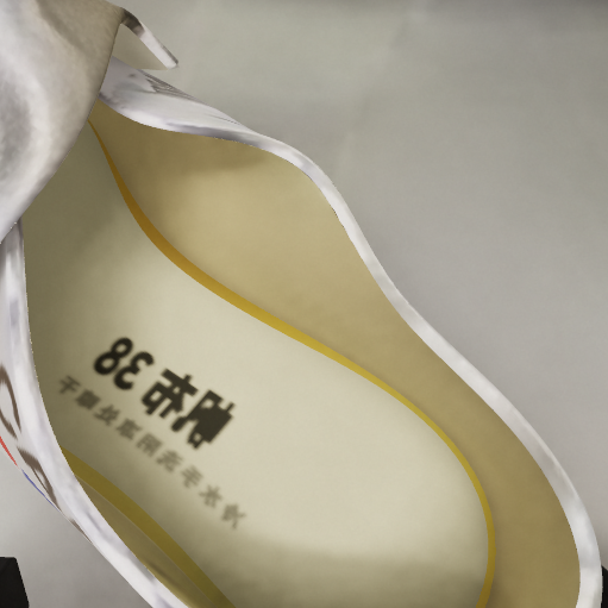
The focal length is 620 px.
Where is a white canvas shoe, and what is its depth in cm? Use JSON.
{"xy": [265, 476], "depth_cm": 13.5}
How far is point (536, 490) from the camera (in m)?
0.10
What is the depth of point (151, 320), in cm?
15.4
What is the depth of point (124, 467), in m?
0.14
